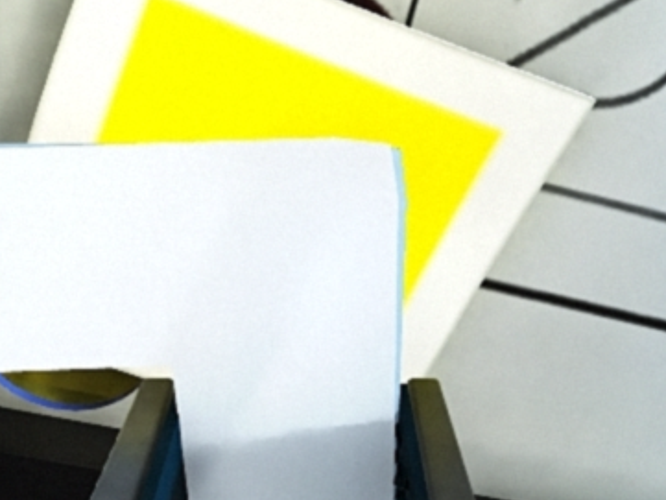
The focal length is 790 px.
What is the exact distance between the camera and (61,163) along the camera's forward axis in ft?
0.392

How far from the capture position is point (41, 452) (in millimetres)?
191

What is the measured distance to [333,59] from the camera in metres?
0.169

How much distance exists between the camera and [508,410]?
20.8 centimetres

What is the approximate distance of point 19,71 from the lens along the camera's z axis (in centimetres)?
17.3

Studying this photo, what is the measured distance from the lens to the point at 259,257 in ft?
0.414

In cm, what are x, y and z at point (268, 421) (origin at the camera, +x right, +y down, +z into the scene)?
(-1.2, 3.0, 13.8)

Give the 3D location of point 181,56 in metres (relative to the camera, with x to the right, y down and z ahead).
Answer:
(-0.032, -0.040, 0.169)

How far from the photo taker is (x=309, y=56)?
16.9cm

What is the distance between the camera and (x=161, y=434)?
0.131 meters

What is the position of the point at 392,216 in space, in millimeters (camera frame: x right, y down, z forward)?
(9, -5, 124)

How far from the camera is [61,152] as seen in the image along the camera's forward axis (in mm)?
119
